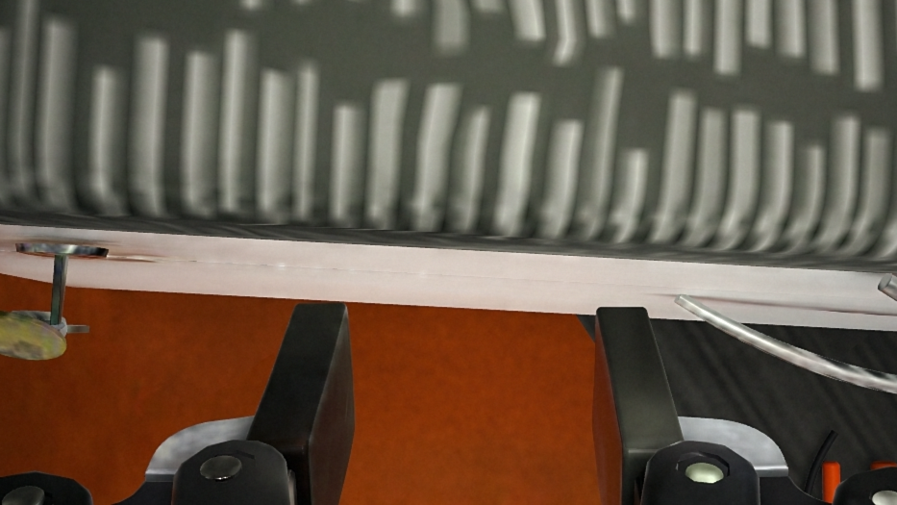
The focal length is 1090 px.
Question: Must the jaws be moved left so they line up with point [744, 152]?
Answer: No.

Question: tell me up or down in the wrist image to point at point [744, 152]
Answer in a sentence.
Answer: To point right at point [744, 152], the image-frame shift for the gripper is up.

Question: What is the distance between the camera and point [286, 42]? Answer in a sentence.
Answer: Point [286, 42] appears at a camera distance of 15.3 centimeters.

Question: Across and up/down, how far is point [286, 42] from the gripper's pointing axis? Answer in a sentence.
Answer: The alignment correction needed for point [286, 42] in the end effector's frame is 2.6 centimeters to the left and 4.6 centimeters up.

